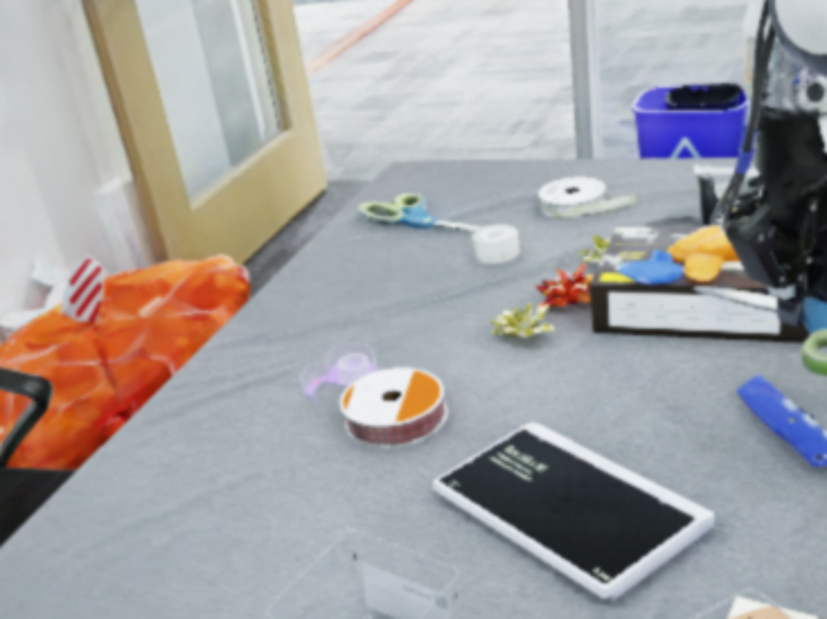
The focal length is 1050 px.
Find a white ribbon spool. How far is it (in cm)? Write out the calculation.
Pixel: (562, 194)
Edges: (538, 198), (635, 198)
Span in pixels = 635 - 538 = 97 px
True span: about 11.8 cm
Depth = focal length * true span / span in pixels = 1050 * 11.8 / 97 = 127.7 cm
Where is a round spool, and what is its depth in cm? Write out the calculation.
Pixel: (384, 406)
Edges: (345, 416), (443, 398)
Span in pixels = sqrt((443 - 345)^2 + (416 - 398)^2) = 100 px
True span: about 9.3 cm
Depth = focal length * true span / span in pixels = 1050 * 9.3 / 100 = 97.7 cm
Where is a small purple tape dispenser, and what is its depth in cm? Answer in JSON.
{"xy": [334, 365], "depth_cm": 111.1}
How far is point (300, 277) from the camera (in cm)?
131.2
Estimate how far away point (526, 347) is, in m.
1.07
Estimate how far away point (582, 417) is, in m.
0.96
